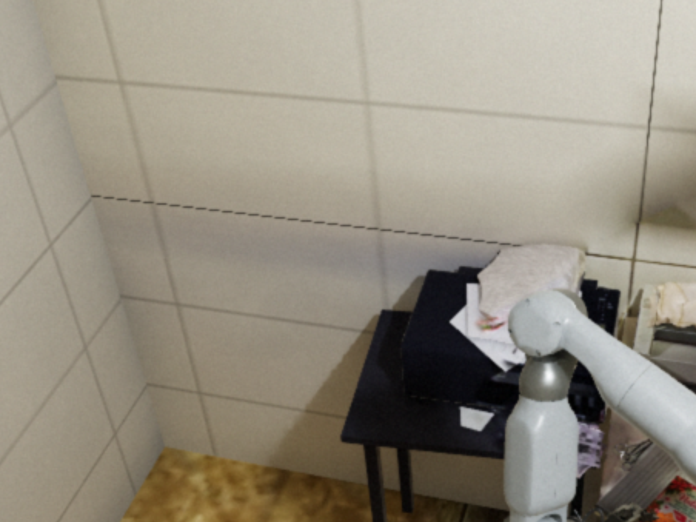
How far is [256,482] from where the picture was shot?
3173 millimetres

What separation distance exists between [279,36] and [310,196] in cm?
41.2

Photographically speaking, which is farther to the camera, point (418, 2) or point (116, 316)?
point (116, 316)

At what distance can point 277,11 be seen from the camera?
2.24m

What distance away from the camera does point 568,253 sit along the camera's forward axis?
2.30m

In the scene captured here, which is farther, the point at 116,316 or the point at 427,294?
the point at 116,316

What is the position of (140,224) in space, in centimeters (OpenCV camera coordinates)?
(-54.1, -9.6, 275.0)

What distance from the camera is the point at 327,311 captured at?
8.963ft

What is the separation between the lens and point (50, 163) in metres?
2.56

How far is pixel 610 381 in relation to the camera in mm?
1441

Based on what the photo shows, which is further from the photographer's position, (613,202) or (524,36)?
(613,202)

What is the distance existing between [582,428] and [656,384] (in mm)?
815

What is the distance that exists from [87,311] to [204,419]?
0.58 meters

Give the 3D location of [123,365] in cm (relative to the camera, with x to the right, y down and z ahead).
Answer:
(-64.5, 30.2, 301.5)

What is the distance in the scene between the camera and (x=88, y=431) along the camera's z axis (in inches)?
112.95

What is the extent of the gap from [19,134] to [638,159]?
1.39 meters

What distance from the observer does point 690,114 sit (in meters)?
2.08
